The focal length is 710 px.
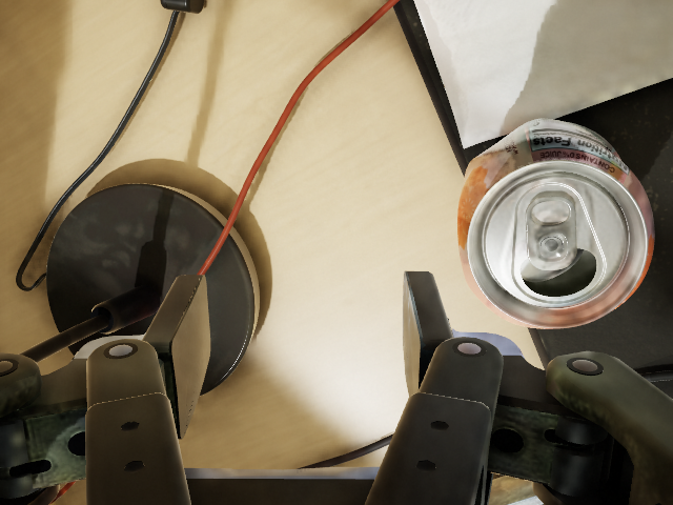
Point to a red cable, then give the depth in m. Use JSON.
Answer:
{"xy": [266, 147], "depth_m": 0.343}

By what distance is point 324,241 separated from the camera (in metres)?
0.37

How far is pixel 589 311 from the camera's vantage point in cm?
22.5

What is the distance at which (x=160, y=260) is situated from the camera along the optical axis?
0.37 meters

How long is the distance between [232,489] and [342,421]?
30.1 centimetres

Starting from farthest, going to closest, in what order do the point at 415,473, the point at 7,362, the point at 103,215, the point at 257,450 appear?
the point at 257,450, the point at 103,215, the point at 7,362, the point at 415,473

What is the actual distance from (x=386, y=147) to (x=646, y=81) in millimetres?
119

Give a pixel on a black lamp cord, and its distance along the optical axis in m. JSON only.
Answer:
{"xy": [51, 219], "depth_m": 0.394}

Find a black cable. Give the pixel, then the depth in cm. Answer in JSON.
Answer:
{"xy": [360, 452], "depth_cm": 38.5}

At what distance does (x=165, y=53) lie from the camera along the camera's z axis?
0.36m

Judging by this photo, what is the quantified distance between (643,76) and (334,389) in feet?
0.71

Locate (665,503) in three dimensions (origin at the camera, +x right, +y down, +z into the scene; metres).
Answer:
(0.045, 0.034, 0.097)

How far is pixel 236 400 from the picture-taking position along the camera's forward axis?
40.2cm

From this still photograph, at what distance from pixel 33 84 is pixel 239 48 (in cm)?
12.2

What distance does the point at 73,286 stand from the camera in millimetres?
388

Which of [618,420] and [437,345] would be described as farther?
[437,345]

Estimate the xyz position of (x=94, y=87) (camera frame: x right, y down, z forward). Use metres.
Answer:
(-0.130, -0.088, 0.379)

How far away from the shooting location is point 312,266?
1.221 feet

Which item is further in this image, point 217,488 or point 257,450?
point 257,450

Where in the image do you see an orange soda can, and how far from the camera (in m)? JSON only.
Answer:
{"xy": [539, 187], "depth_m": 0.221}

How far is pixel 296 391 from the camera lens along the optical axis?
15.43 inches
